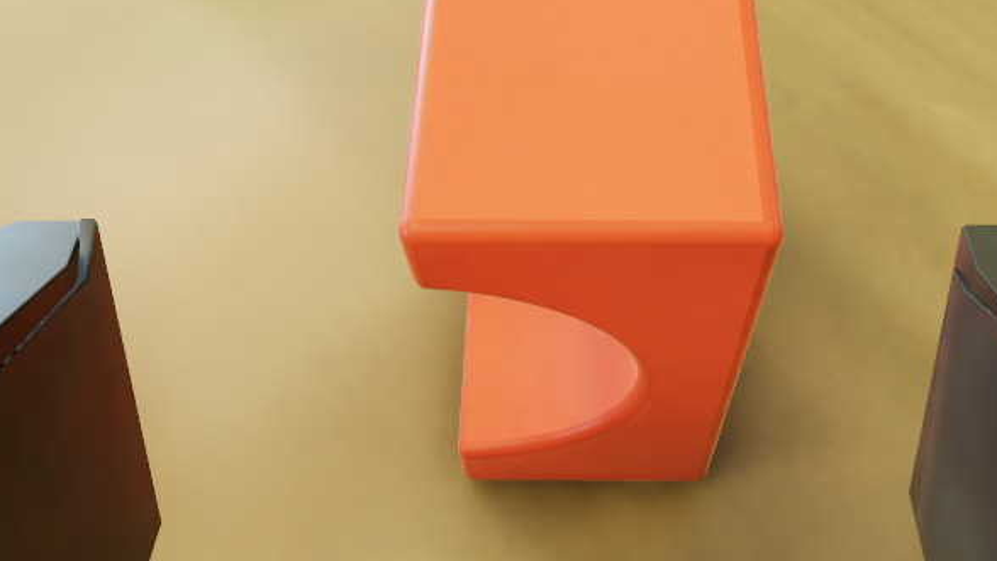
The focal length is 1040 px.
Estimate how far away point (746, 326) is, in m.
0.092
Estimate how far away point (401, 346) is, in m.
0.138
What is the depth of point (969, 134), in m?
0.158
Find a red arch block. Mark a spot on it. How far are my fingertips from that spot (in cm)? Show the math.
Where the fingertips would meet: pixel (537, 384), depth ≈ 7.3 cm
Red arch block: pixel (643, 148), depth ≈ 8.3 cm
Ahead = object depth - fingertip depth = 8.3 - 7.3 = 1.0 cm
Right of the fingertips ≈ 0.8 cm
Down from the fingertips ≈ -1.7 cm
Straight-line distance = sqrt(ahead^2 + right^2 + down^2) = sqrt(1.0^2 + 0.8^2 + (-1.7)^2) = 2.1 cm
